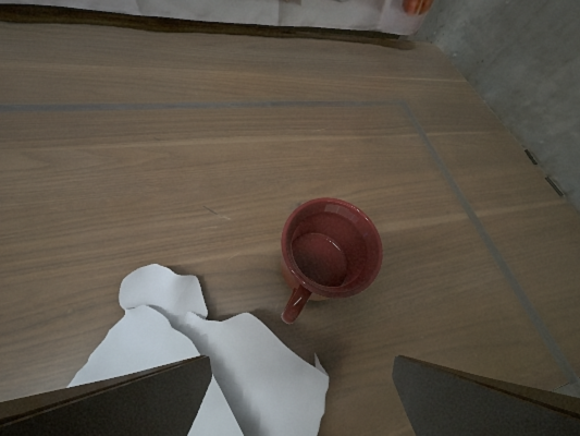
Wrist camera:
Q: From the camera, how far is the point at column 305, row 97?
A: Around 15.3 in.
Q: Does the red cup at column 331, row 256 lie beyond 20 in of the camera? Write 1 for yes and 0 for no.
A: 0
Q: What's the distance to the point at column 53, row 183 from the camera position?
A: Around 10.5 in.
Q: depth from camera for the point at column 54, row 148
A: Around 11.3 in.
Q: Is the distance from the camera to the point at column 63, row 411 smaller than the distance from the camera to the point at column 267, row 135? Write 1 for yes and 0 for no.
A: 1
Q: Is the point at column 88, row 61 set back farther from the camera than the point at column 369, row 283? Write 1 for yes and 0 for no.
A: 1
